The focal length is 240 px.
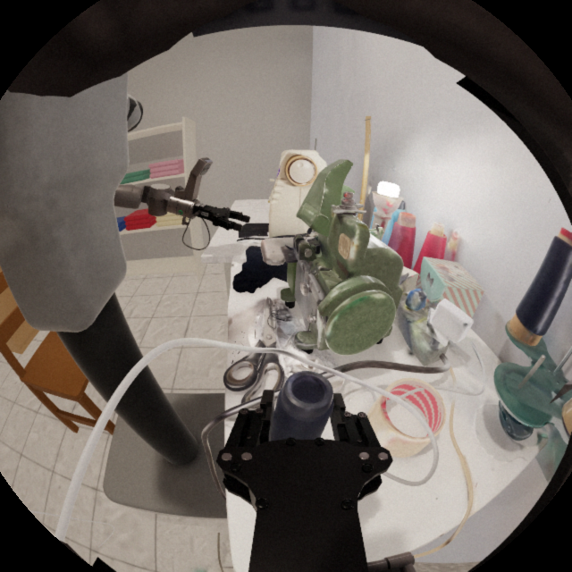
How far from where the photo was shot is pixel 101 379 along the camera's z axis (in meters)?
0.289

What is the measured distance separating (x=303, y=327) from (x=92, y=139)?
1.392 feet

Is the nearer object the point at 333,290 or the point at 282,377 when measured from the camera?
the point at 333,290

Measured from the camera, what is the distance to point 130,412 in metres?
0.350

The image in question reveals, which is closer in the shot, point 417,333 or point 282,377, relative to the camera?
point 282,377

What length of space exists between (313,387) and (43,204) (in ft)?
0.943

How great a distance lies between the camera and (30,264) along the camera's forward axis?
14.8 cm

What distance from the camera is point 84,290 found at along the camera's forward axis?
21.1 centimetres

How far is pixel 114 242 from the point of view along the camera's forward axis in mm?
285

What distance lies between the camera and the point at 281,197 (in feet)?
2.192

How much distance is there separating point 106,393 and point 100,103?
0.456 metres

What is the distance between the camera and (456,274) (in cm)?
38.9

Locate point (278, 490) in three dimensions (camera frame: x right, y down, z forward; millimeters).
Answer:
(-3, 91, 77)

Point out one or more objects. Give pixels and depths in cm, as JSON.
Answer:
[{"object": "dark navy thread cone", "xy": [548, 281], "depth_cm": 17.3}, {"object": "black handled scissors", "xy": [251, 359], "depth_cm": 33.1}, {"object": "lit white bulb lamp", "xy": [387, 192], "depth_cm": 42.7}, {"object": "green overlock machine", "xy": [336, 264], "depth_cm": 30.0}]

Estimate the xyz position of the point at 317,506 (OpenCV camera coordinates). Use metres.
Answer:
(0.013, 0.093, 0.067)

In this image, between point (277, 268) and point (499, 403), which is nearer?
point (499, 403)

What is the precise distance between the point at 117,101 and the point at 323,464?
0.441 metres

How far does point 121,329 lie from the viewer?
12.50 inches
